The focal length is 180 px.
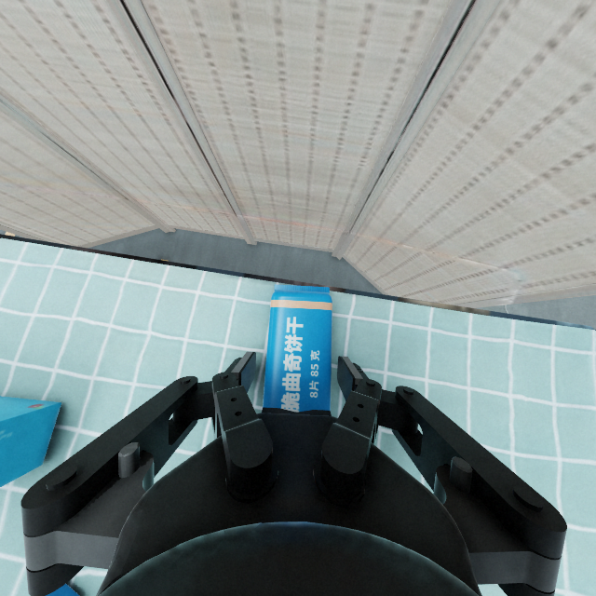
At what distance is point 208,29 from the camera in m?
0.28

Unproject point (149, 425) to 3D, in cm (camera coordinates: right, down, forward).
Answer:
(-5.6, 4.8, 6.6)

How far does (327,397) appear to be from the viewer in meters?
0.13

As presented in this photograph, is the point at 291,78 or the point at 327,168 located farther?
the point at 327,168

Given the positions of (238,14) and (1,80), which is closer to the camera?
(238,14)

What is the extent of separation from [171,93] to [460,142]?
0.57m

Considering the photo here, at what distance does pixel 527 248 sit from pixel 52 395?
2.451 ft

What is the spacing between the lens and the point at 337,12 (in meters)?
0.25

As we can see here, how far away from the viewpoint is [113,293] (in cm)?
17.9

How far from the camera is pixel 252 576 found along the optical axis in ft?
0.06

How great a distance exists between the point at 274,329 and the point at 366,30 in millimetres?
448

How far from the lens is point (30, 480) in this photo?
0.15 meters

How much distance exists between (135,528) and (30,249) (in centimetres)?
30.7

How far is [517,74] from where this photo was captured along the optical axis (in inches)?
9.22

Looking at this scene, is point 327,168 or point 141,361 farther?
point 327,168

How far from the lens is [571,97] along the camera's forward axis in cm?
22.0

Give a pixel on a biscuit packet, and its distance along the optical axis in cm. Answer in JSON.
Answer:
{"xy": [295, 381], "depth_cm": 13.2}

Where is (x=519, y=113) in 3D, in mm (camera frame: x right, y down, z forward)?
(320, -268, 254)
